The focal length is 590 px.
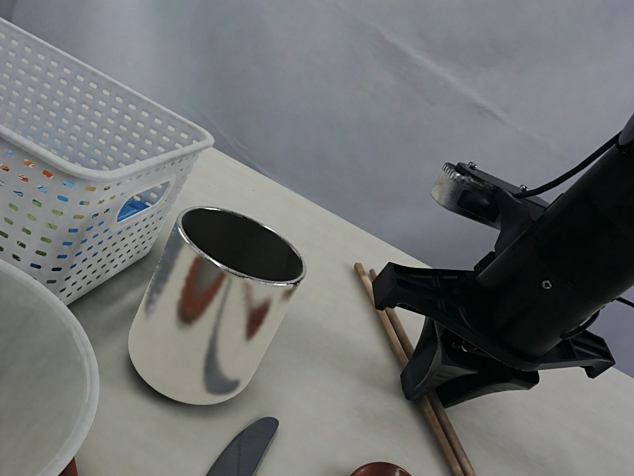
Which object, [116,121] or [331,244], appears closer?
[116,121]

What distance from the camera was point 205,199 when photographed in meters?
0.53

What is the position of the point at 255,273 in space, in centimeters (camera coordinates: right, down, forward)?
(-3.3, 1.9, 31.9)

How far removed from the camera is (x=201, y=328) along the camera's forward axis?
0.861ft

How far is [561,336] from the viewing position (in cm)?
31.7

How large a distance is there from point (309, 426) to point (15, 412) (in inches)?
6.41

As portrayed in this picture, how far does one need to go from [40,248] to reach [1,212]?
0.02 m

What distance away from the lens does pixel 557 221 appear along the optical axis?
296mm

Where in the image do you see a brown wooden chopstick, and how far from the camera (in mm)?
(357, 266), 534 mm

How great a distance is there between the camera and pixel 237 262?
1.050 feet

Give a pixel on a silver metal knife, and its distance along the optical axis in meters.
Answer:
[248,456], 0.276 meters

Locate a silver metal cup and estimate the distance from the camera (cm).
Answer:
[233, 288], 25.5 cm

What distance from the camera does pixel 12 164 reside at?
0.26m

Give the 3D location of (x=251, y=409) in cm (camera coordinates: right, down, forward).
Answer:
(-3.4, 9.0, 31.1)

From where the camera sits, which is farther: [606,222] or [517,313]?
[517,313]

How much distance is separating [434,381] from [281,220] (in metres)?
0.25

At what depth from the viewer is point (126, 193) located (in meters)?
0.29

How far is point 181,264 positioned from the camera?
0.26 metres

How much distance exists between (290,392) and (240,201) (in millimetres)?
260

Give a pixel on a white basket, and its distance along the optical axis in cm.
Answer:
[115,257], 33.7 cm

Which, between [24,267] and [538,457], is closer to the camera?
[24,267]
